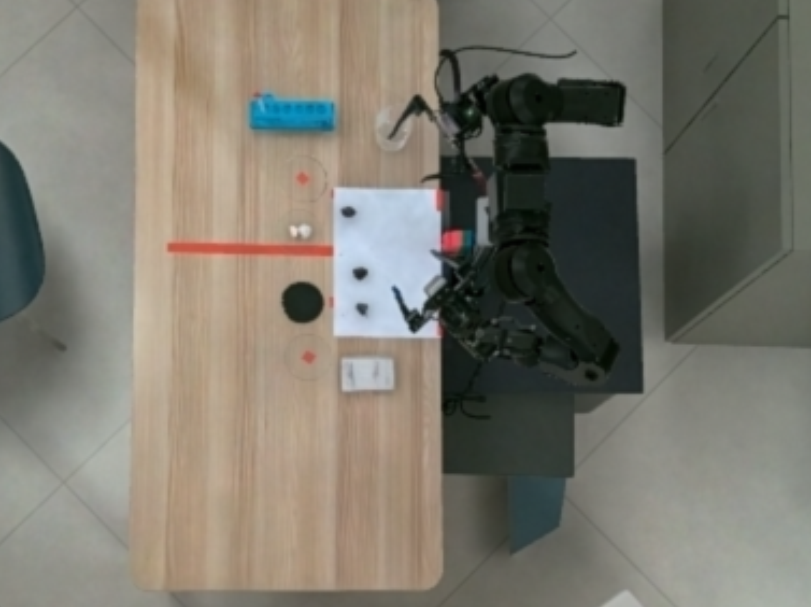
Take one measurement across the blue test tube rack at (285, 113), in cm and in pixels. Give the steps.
True size ≈ 17.0 cm
Opposite edges: (249, 110), (335, 113)
Apparent size = √((335 - 249)² + (113 - 110)²) = 86 px
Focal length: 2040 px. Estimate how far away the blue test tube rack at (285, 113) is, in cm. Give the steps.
Depth = focal length · true size / apparent size = 2040 · 17.0 / 86 = 403.3 cm
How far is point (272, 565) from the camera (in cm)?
388.7
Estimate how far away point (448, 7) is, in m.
4.889
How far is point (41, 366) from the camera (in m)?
4.677
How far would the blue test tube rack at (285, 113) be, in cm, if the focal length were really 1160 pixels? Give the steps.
Depth = focal length · true size / apparent size = 1160 · 17.0 / 86 = 229.3 cm
